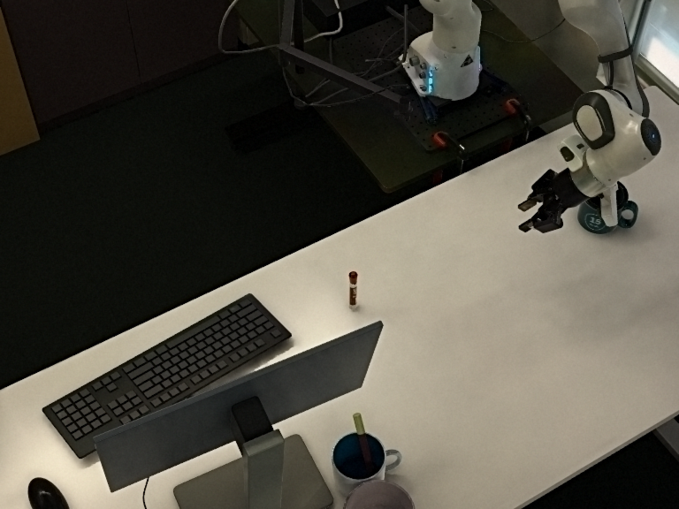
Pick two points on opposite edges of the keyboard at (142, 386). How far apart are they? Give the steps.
Actual size ≈ 49.7 cm
Edges: (60, 434), (271, 313)
Size in pixels = sqrt((271 - 60)^2 + (434 - 313)^2) = 243 px
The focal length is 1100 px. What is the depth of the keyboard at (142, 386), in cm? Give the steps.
Depth = focal length * actual size / size in pixels = 1100 * 49.7 / 243 = 225.0 cm
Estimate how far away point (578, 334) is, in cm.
235.1
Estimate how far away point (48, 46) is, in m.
3.603
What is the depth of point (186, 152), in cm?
381.7
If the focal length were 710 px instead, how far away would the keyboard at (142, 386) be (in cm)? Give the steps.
Depth = focal length * actual size / size in pixels = 710 * 49.7 / 243 = 145.2 cm
